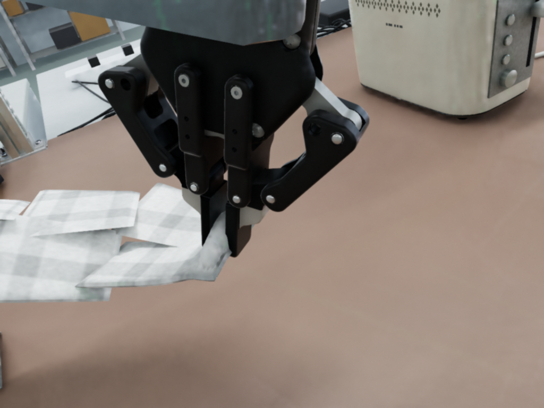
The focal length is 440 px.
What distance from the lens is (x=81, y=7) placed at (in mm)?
102

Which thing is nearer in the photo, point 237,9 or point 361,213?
point 237,9

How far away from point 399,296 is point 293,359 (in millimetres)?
105

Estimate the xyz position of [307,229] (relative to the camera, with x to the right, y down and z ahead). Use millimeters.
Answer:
(38, 28, 469)

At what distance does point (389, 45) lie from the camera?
0.602m

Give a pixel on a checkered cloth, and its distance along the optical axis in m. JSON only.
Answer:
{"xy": [55, 226], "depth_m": 0.285}

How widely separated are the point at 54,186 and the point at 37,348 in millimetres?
333

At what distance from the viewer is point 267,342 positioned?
365mm

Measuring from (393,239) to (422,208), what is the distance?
0.182 feet

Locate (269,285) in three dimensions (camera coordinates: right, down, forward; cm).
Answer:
(-0.3, 7.7, 41.7)

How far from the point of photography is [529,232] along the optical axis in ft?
1.310

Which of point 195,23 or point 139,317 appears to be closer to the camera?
point 195,23

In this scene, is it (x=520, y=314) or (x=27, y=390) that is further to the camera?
(x=27, y=390)

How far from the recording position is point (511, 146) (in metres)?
0.510

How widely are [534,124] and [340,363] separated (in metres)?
0.400

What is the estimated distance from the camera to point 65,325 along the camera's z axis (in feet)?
1.415

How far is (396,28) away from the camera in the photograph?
577 mm

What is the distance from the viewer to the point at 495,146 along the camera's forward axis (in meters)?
0.516
